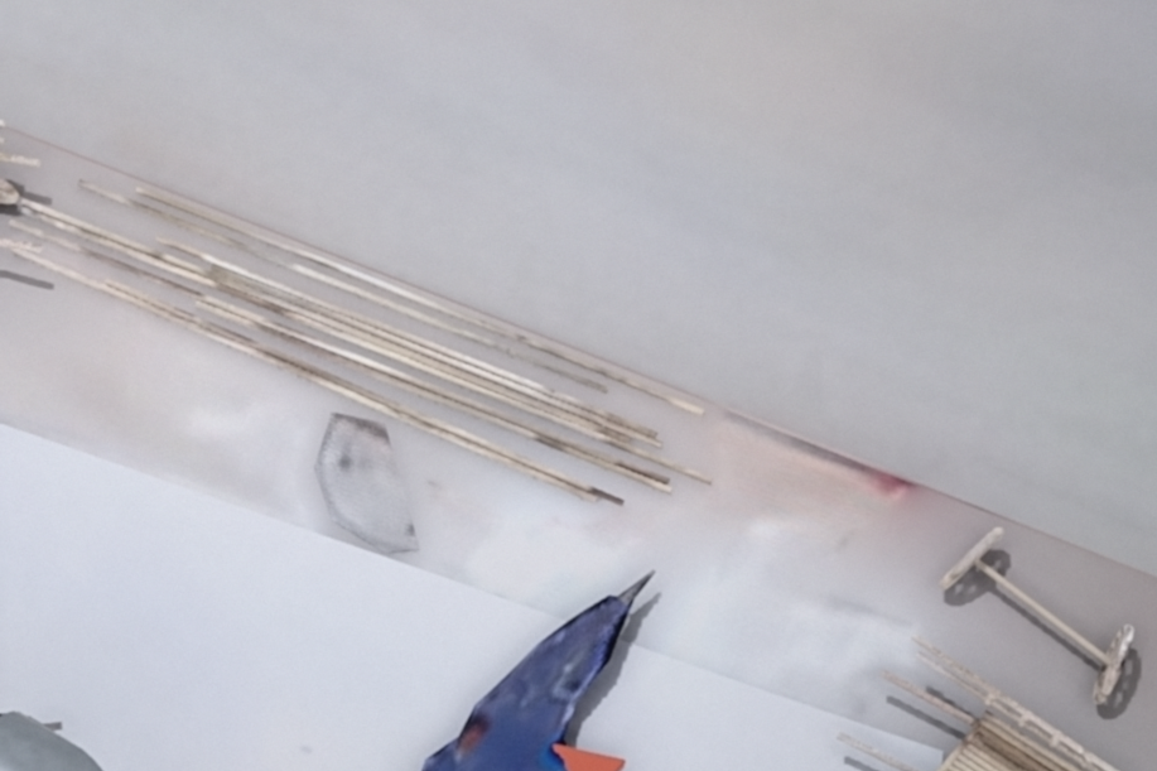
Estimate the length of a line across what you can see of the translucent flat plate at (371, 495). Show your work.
True size: about 3.5 cm
Edges: (323, 495), (398, 474)
Size in pixels = sqrt((398 - 323)^2 + (495 - 474)^2) = 78 px
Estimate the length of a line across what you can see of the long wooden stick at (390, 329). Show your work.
True size: about 24.7 cm
Edges: (156, 237), (657, 434)
Size in pixels = sqrt((657 - 156)^2 + (434 - 237)^2) = 538 px
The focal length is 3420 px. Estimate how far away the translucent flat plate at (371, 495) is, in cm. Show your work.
Depth = focal length * true size / size in pixels = 3420 * 3.5 / 78 = 153.5 cm
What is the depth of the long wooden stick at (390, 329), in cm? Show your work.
Depth = focal length * true size / size in pixels = 3420 * 24.7 / 538 = 157.0 cm
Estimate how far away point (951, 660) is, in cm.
144.9
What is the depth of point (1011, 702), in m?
1.443
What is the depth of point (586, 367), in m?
1.554
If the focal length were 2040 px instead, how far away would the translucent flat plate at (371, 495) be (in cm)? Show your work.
Depth = focal length * true size / size in pixels = 2040 * 3.5 / 78 = 91.5 cm
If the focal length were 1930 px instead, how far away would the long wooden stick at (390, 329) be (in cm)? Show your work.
Depth = focal length * true size / size in pixels = 1930 * 24.7 / 538 = 88.6 cm
